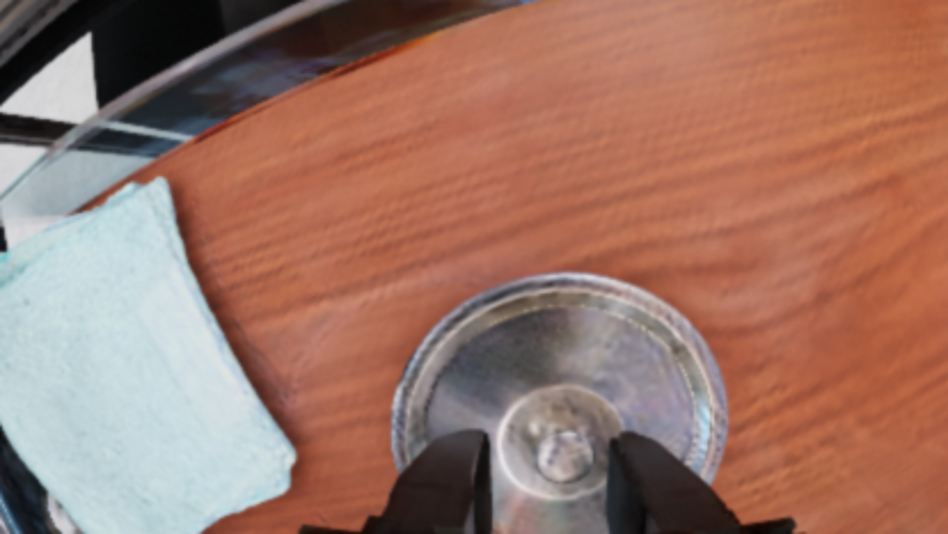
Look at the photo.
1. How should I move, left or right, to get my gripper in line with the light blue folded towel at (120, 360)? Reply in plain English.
Hmm, left.
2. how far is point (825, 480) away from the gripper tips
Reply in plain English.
About 10.2 cm straight-line.
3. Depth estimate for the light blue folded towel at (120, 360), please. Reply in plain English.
Somewhere near 12.9 cm.
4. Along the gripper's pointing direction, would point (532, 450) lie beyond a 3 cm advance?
No.
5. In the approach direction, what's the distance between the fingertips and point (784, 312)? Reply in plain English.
It's 1.7 cm.
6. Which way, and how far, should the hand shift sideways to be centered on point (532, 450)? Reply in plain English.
Around 0.4 cm to the left.
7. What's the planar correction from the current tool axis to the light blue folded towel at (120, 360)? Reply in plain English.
Move 14.0 cm to the left and 2.1 cm up.
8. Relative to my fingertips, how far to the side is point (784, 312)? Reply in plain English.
Just about 7.1 cm to the right.
